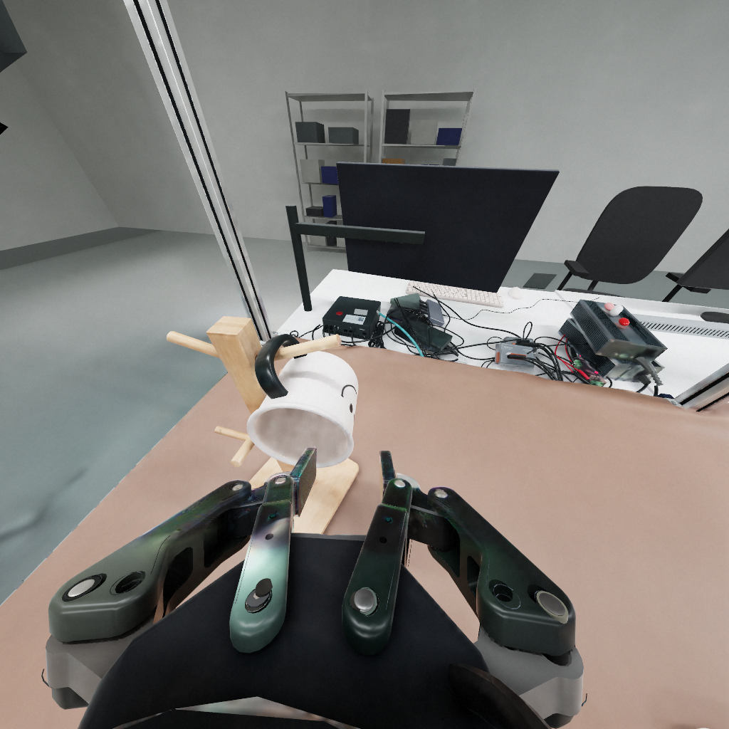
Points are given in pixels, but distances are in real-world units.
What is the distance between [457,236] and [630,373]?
2.070ft

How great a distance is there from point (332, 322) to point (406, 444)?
1.568ft

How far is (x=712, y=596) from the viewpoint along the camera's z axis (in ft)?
1.016

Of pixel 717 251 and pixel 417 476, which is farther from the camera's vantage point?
pixel 717 251

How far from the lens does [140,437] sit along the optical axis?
1260 millimetres

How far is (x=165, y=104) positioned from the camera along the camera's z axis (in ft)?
1.232

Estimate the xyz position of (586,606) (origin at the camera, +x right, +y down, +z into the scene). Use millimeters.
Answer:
(302, 330, 300)

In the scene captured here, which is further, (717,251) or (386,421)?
(717,251)

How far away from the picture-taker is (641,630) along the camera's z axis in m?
0.286

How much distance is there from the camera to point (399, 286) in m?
1.119

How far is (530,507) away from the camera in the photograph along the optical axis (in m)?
0.387

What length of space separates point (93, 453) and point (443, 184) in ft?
6.594

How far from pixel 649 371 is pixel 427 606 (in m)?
0.899

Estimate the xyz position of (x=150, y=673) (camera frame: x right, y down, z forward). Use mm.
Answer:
(-44, 63, 45)

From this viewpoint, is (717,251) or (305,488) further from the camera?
(717,251)

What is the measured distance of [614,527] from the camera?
1.206ft

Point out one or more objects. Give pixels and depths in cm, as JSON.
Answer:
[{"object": "white cup", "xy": [295, 416], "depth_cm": 25.9}]

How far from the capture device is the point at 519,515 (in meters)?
0.377
